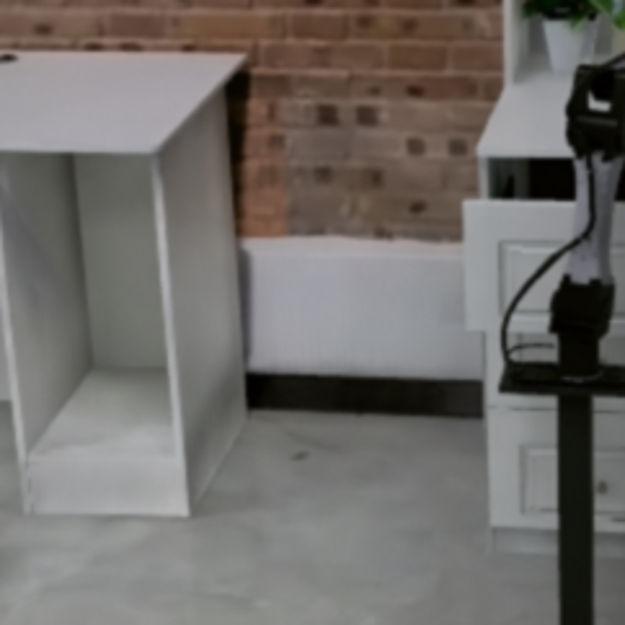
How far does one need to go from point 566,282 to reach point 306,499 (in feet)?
3.55

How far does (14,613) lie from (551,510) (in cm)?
95.6

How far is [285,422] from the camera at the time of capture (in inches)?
192.01

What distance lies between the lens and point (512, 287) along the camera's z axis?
3.83 metres

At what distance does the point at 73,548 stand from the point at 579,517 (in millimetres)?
1084

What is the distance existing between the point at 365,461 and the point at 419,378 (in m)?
0.26

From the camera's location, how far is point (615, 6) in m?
4.37

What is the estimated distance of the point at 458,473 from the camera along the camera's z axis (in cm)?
460.9

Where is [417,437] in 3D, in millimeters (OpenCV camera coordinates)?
(208, 250, 4776)

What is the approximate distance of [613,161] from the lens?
11.694 feet

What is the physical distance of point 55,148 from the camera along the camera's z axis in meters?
4.19

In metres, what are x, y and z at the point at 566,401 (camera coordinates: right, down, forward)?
(0.387, 0.135, 3.649)

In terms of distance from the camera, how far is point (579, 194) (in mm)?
3589

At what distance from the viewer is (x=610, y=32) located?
451.0 cm
